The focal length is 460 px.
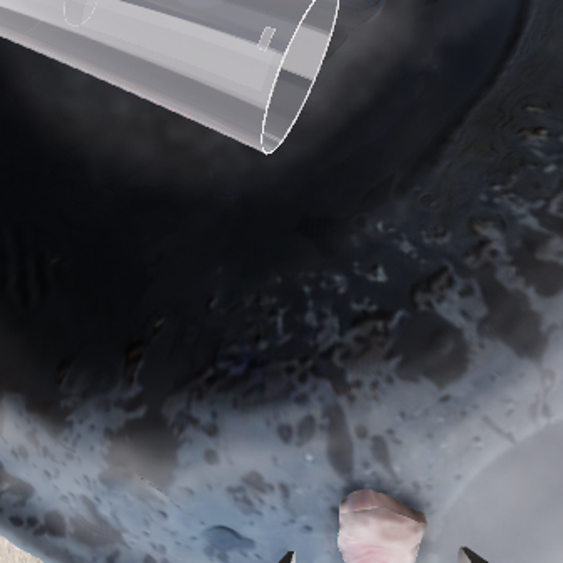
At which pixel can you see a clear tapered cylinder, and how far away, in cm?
(268,20), 16.9 cm

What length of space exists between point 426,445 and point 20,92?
0.319 m

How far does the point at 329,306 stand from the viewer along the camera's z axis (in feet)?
0.518

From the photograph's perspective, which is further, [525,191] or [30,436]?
[30,436]

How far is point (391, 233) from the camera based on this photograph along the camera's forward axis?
166mm

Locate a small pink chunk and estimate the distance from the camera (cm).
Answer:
[375,532], 12.0 cm

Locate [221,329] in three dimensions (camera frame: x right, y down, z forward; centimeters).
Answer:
(-2.3, 1.9, 17.5)

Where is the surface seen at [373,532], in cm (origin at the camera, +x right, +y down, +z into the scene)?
(2.4, 7.4, 12.0)

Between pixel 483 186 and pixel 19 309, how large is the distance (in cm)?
19.8

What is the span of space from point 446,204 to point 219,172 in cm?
16.4

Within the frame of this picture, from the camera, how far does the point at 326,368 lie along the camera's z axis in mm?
140

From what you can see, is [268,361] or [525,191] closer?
[525,191]

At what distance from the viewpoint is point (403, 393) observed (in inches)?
4.85

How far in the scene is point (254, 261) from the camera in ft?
0.680

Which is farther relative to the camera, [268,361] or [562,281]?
[268,361]

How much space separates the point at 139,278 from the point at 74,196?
0.273 ft

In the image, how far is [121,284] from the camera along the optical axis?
21.5 cm

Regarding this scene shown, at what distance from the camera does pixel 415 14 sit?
227mm

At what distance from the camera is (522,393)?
113 millimetres
